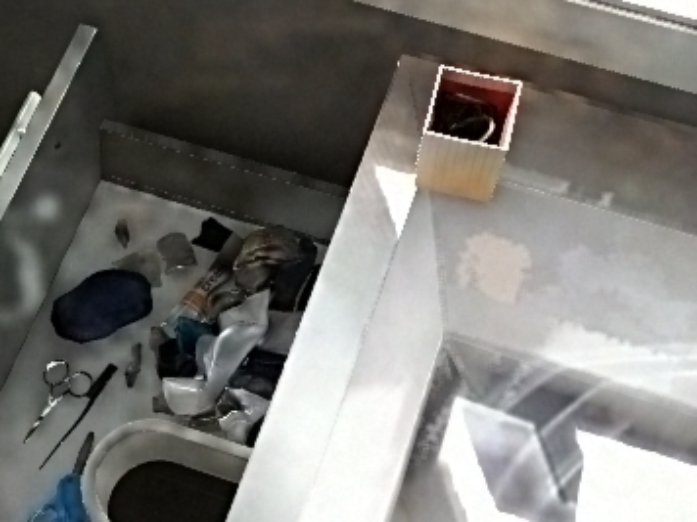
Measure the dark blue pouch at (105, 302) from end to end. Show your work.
Actual size ≈ 10.6 cm
Edges: (55, 329), (148, 280)
Size in the image = √((148 - 55)² + (329 - 280)²) = 105 px
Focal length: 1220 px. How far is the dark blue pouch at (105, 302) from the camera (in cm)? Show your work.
Depth = focal length · actual size / size in the image = 1220 · 10.6 / 105 = 123.2 cm
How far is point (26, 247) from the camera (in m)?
1.164
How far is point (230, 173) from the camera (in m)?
1.242
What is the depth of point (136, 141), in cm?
125.7
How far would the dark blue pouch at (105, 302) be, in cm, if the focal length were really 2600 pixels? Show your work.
Depth = focal length · actual size / size in the image = 2600 · 10.6 / 105 = 262.5 cm
